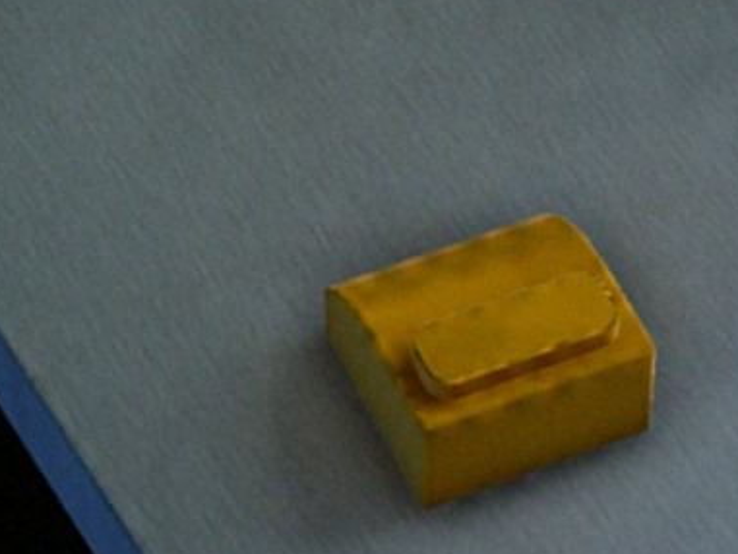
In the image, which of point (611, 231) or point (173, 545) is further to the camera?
point (611, 231)

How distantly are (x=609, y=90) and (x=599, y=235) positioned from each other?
25 mm

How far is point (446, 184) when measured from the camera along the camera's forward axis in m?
0.50

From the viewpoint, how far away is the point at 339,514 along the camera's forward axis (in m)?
0.46

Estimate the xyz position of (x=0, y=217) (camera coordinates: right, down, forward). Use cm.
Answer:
(-4.8, -0.8, 49.4)

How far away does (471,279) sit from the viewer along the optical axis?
0.47 m

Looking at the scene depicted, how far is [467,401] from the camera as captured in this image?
1.485 feet

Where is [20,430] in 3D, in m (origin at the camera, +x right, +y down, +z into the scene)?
(-0.045, 0.020, 0.493)

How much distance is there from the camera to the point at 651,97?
1.658 ft

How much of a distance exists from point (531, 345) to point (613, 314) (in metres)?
0.01

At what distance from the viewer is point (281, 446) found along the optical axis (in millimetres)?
470

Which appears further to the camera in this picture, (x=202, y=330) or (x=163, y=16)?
(x=163, y=16)

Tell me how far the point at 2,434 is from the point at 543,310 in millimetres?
334

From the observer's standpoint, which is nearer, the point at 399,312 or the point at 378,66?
the point at 399,312

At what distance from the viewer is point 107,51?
512 mm

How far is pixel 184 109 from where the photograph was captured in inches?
19.89

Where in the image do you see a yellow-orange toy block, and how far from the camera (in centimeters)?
[551,382], 45.5 centimeters
